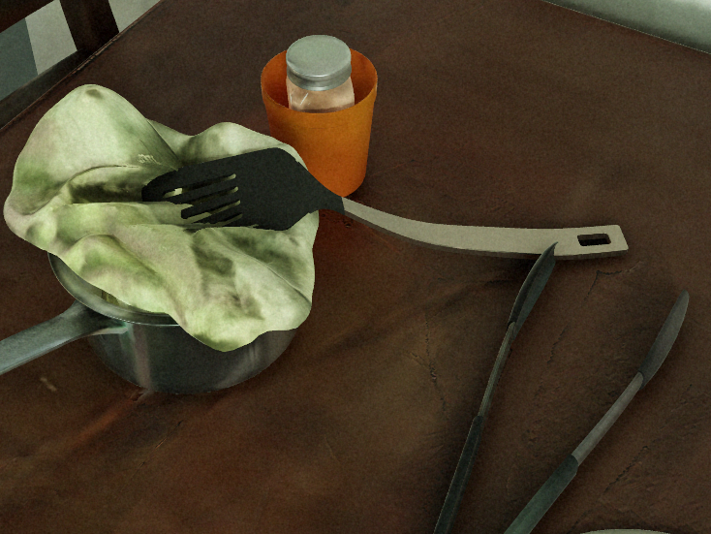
What's the z-distance of the kitchen utensils @ 522,521 from the camera in inches? -> It's 25.6 in away.
camera to the spot at 131,41 longer than camera to the light green cloth @ 218,287? -> yes
Distance from the kitchen utensils @ 522,521 to the light green cloth @ 218,287 in inches? -> Straight line: 7.9 in.
I'm trying to figure out if the spot at 200,289 or the spot at 421,14 is closer to the camera. Which? -> The spot at 200,289 is nearer the lens.
I'm checking: the spot at 586,360 further than 10 in from the camera? -> yes
Based on this photo, what's the distance between the spot at 704,445 and the black slotted spatula @ 270,180 in inches? -> 11.5 in or so.
How far into the scene is the black slotted spatula @ 270,180, counting from the camera in inches? -> 28.5 in from the camera.
